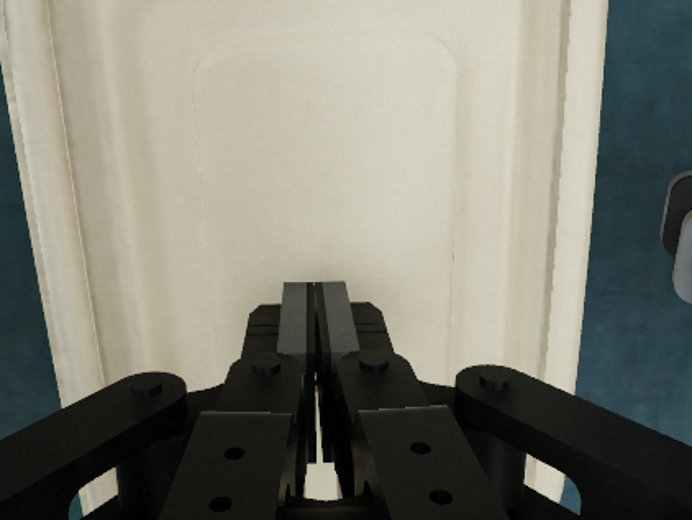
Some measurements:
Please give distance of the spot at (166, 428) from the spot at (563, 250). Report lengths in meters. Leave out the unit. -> 0.105
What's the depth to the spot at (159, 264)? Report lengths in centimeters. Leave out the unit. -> 15.4
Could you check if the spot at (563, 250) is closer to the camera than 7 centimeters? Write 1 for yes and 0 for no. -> 0
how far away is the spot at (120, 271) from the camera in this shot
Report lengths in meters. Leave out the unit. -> 0.156
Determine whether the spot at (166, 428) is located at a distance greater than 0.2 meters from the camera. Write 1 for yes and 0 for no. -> 0
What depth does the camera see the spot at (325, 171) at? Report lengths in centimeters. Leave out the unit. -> 15.1
